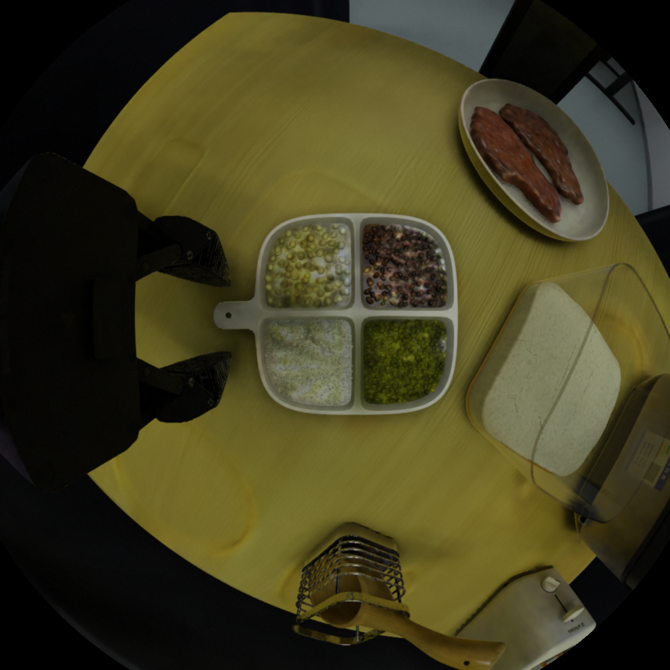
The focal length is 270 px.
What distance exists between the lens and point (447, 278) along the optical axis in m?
0.21

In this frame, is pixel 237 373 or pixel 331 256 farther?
pixel 237 373

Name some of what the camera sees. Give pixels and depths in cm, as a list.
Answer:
- rice grains [280,329]: 21.6 cm
- white divided dish [243,313]: 20.9 cm
- clear container [546,366]: 12.8 cm
- metal utensil holder [349,534]: 21.6 cm
- green mung beans [378,394]: 21.6 cm
- soybeans [319,292]: 21.3 cm

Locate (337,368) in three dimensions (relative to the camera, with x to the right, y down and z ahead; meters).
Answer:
(0.002, 0.026, 0.215)

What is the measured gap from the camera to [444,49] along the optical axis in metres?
0.81

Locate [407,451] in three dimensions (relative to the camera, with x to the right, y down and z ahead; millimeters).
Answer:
(68, 109, 231)

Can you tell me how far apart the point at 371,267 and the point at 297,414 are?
0.14 meters

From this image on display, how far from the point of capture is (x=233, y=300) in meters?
0.23

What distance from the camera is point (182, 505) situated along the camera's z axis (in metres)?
0.25

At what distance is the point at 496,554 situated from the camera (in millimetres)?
235

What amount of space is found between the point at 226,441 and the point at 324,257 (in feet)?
0.65

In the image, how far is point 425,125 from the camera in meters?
0.21

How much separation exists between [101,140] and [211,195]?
29.4cm

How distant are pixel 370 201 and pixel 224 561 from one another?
46.1cm

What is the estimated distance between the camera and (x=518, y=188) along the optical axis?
0.20 metres

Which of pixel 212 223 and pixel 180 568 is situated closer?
pixel 212 223

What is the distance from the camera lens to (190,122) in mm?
222

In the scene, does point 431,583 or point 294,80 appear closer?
point 294,80
